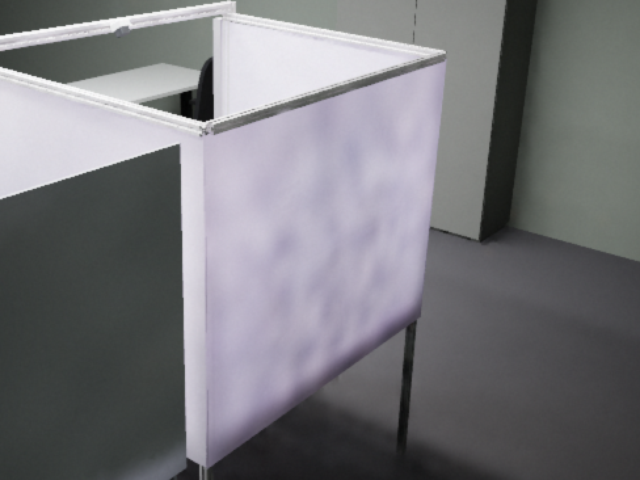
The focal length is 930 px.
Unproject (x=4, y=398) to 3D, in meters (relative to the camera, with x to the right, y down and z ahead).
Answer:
(-0.696, 0.349, 2.033)

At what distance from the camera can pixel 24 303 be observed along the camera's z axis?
2009 millimetres

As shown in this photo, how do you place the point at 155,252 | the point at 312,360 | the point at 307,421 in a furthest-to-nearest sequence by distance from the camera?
the point at 307,421 > the point at 312,360 > the point at 155,252

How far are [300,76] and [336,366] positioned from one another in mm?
1205

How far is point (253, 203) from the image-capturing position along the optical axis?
2.61 m

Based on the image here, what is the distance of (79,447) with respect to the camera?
2271mm

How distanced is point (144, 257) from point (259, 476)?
1757 mm

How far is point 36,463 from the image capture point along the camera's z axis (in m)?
2.16

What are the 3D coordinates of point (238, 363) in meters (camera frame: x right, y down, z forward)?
(-0.243, 0.367, 2.747)

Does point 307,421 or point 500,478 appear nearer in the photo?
point 500,478

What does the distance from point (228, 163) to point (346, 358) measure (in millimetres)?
1093

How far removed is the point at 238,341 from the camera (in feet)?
8.91

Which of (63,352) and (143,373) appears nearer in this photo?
(63,352)

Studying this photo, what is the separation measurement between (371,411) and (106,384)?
7.033 ft

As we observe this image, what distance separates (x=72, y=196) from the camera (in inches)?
80.43

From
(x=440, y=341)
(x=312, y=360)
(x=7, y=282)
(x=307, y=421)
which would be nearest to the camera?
(x=7, y=282)

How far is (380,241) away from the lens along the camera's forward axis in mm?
3281

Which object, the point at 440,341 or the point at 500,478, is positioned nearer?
the point at 500,478

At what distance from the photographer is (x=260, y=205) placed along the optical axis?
2.63 m

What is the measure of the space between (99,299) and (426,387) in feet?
8.38

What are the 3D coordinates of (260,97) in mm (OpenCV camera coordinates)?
(-250, -596, 3893)

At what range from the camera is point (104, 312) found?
2220mm

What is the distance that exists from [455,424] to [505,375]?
53.2 centimetres
